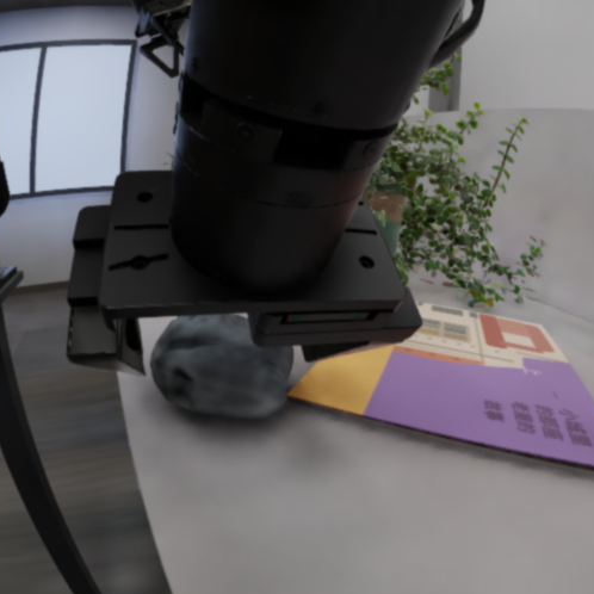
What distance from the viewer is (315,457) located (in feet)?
0.521

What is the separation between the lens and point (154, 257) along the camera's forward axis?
0.374ft

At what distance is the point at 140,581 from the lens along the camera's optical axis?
0.689 meters

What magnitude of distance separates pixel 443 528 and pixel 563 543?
0.052m

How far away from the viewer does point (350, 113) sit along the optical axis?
2.80 inches

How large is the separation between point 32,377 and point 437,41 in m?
2.080

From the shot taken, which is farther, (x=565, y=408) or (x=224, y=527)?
(x=565, y=408)

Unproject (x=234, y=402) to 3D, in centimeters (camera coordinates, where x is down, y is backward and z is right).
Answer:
(4.9, -17.6, -3.0)

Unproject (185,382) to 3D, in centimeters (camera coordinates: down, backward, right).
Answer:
(4.2, -18.5, -5.6)

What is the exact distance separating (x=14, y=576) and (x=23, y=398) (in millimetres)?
981

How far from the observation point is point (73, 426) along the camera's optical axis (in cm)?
126.8

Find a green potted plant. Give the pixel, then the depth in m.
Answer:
[394,189], 0.547 m

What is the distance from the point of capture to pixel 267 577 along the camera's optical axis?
3.79 inches

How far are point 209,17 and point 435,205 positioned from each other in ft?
1.589

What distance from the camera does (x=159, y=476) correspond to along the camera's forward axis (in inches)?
5.43

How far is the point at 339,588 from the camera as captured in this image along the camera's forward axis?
9.3 centimetres

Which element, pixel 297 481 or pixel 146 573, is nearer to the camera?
pixel 297 481

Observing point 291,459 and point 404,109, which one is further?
point 291,459
